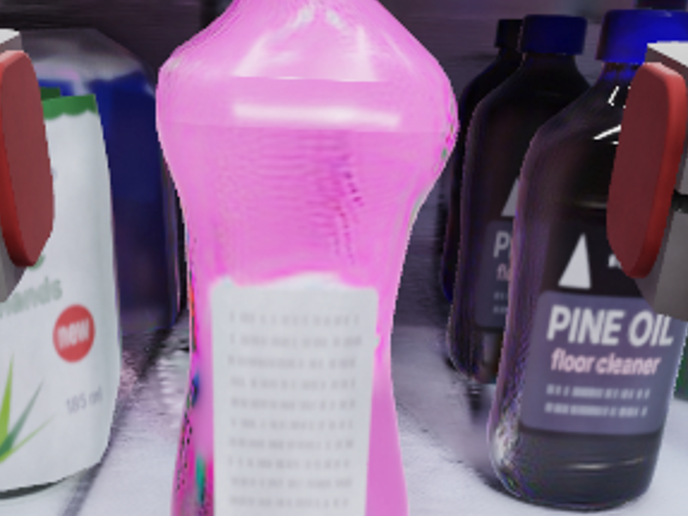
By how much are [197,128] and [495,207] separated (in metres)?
0.232

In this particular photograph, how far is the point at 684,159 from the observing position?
0.110 metres

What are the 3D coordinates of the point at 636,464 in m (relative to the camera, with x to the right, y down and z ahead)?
(0.119, 0.085, 0.311)

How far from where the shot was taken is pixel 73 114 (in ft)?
1.007

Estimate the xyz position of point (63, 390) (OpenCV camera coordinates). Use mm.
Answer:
(-115, 54, 308)

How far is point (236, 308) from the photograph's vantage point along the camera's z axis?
0.688ft

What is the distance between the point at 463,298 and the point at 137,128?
0.215 m

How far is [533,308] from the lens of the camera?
0.972 feet

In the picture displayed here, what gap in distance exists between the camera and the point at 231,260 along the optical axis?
0.206 metres

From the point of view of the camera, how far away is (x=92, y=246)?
323 millimetres

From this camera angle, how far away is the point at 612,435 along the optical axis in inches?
12.04

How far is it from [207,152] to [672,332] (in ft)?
0.640

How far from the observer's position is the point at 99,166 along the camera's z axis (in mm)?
324
